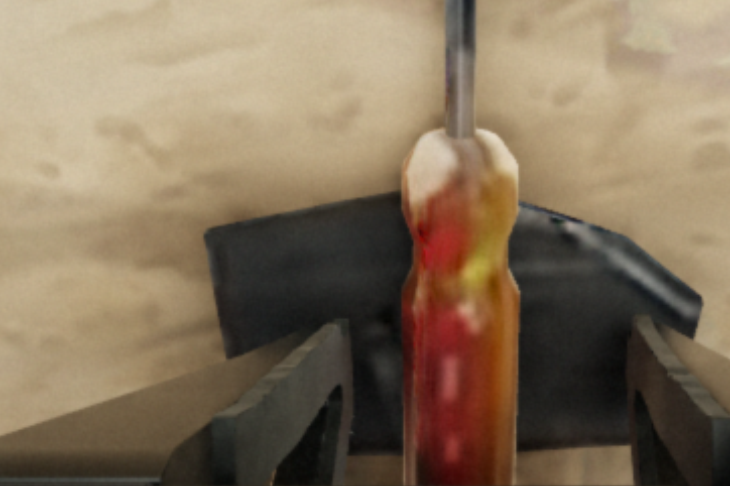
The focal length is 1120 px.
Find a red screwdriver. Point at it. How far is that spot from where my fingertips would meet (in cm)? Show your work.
Where the fingertips would meet: at (490, 352), depth ≈ 18.2 cm
Red screwdriver: at (464, 311), depth ≈ 16.5 cm
Ahead = object depth - fingertip depth = 16.5 - 18.2 = -1.7 cm
Right of the fingertips ≈ -0.3 cm
Down from the fingertips ≈ -0.9 cm
Total distance = √(ahead² + right² + down²) = √((-1.7)² + (-0.3)² + (-0.9)²) = 1.9 cm
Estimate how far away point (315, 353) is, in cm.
15.0
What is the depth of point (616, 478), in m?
0.201
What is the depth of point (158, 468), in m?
0.102
